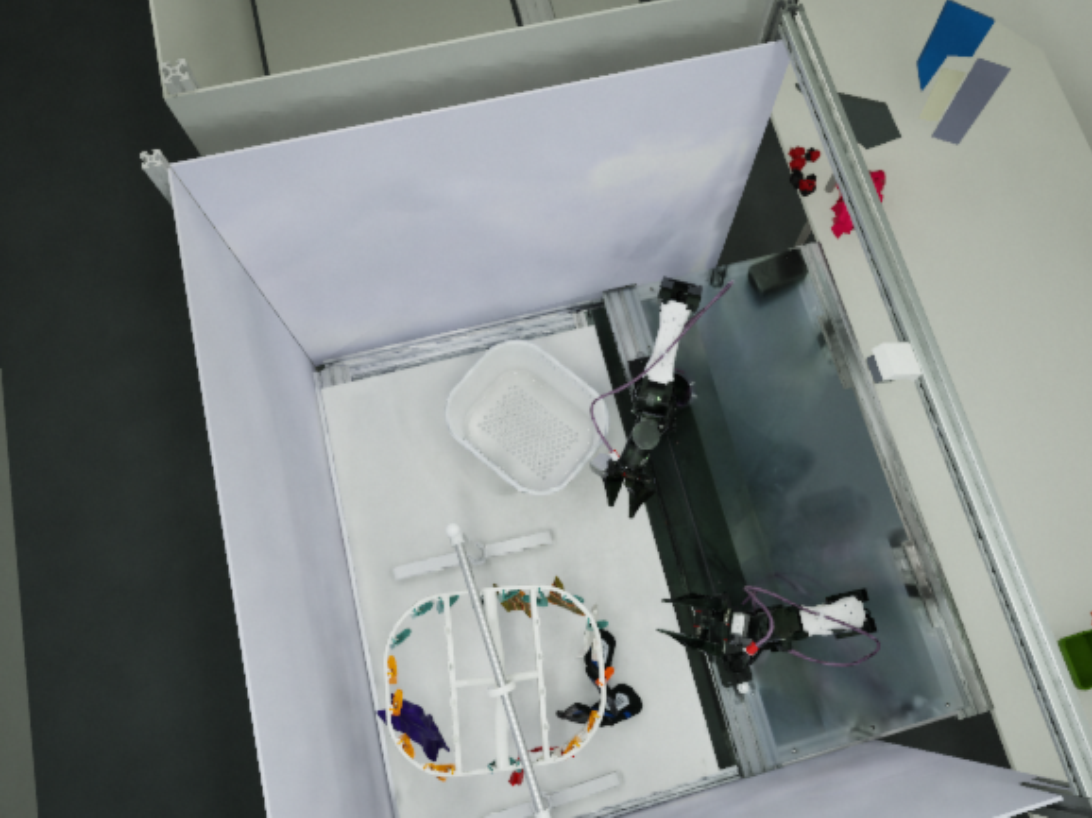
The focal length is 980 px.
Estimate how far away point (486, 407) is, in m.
2.412
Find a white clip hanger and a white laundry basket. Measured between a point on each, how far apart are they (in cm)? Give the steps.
White clip hanger: at (501, 733), depth ~ 176.3 cm
White laundry basket: at (526, 426), depth ~ 240.2 cm
Difference in the image plane ~ 51.6 cm
Depth difference = 240.2 - 176.3 = 63.9 cm
Total distance = sqrt(difference in the image plane**2 + depth difference**2) = sqrt(51.6**2 + 63.9**2) = 82.1 cm
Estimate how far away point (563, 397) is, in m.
2.421
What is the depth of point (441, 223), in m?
1.969
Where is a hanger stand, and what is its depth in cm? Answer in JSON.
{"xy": [461, 558], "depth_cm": 174.7}
